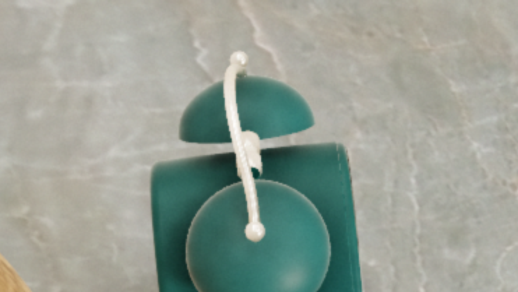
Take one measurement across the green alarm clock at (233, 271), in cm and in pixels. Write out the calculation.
Physical span: about 5.3 cm
Edge pixels: (157, 279), (359, 259)
Span in the image = sqrt((359 - 157)^2 + (279 - 259)^2) = 203 px
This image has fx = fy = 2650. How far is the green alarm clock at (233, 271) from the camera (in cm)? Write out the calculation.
Distance from the camera = focal length * physical span / span in the image = 2650 * 5.3 / 203 = 69.2 cm
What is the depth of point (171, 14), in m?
0.884
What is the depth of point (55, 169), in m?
0.827
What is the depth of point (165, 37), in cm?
87.5
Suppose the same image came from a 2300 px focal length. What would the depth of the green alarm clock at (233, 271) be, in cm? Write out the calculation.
Distance from the camera = focal length * physical span / span in the image = 2300 * 5.3 / 203 = 60.0 cm
